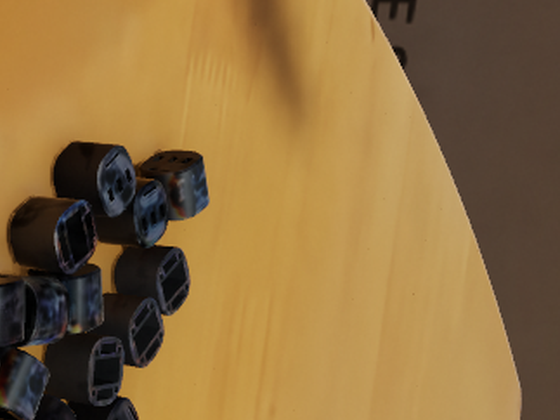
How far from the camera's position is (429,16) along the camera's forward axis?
165.8 cm

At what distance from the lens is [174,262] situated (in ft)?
1.207

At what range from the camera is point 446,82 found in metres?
1.642

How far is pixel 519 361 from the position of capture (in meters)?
1.579

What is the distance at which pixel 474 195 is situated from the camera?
1.617 meters

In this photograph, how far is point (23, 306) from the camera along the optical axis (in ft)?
1.015

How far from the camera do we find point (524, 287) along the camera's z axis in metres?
1.584

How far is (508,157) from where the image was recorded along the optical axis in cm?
160.4

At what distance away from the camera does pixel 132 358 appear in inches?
13.96
